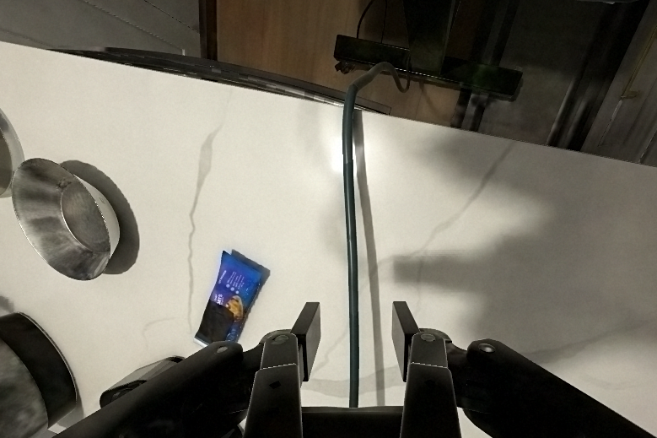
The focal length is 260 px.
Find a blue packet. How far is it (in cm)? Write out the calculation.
Location: (239, 290)
Edge pixels: (209, 297), (247, 310)
Size in pixels = √((247 − 209)² + (310 − 297)²) = 40 px
Real size ≈ 4.6 cm
Distance from the camera = focal length × real size / size in pixels = 260 × 4.6 / 40 = 29.9 cm
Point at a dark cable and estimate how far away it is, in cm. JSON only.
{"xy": [352, 249], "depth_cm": 20.9}
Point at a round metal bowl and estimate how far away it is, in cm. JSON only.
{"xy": [45, 191], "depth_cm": 30.0}
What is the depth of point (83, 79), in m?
0.256
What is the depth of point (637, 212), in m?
0.189
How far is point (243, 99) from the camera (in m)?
0.227
